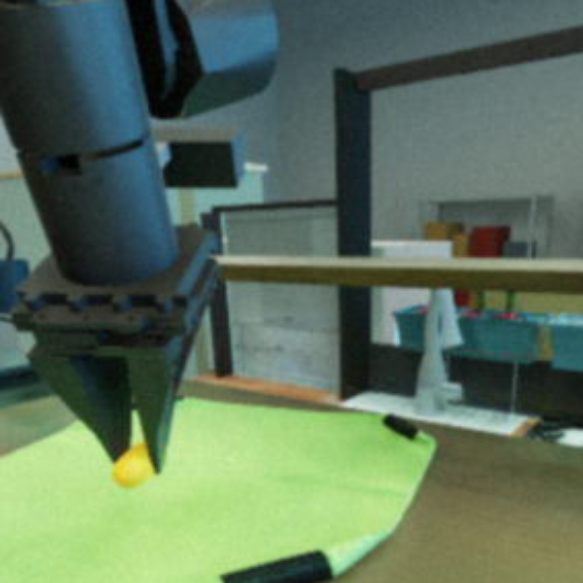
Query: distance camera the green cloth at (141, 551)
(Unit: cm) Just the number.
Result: 27.0
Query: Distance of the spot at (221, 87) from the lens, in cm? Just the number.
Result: 29.4
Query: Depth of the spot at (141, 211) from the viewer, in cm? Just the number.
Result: 26.8
